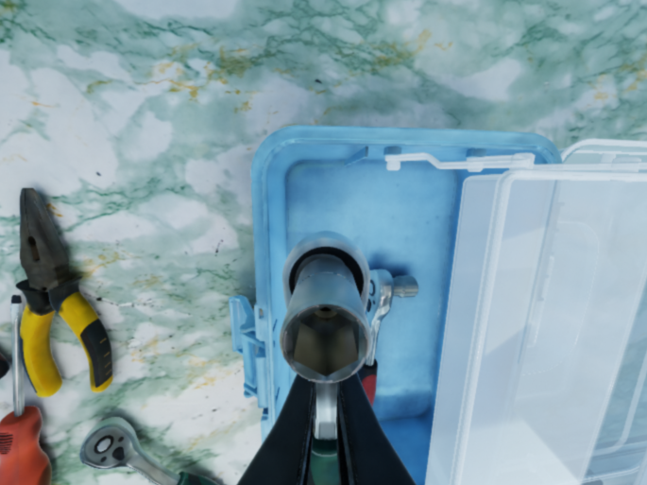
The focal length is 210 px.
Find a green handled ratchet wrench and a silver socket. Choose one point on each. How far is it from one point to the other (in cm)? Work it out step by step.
Green handled ratchet wrench: at (117, 447), depth ≈ 17.9 cm
Silver socket: at (336, 316), depth ≈ 5.2 cm
Gap across the image ≈ 24.3 cm
Depth gap = 17.9 − 5.2 = 12.7 cm
Total distance = √(gap across the image² + depth gap²) = √(24.3² + 12.7²) = 27.4 cm
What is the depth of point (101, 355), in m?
0.17
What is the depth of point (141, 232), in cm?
16.5
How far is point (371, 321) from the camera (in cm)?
17.2
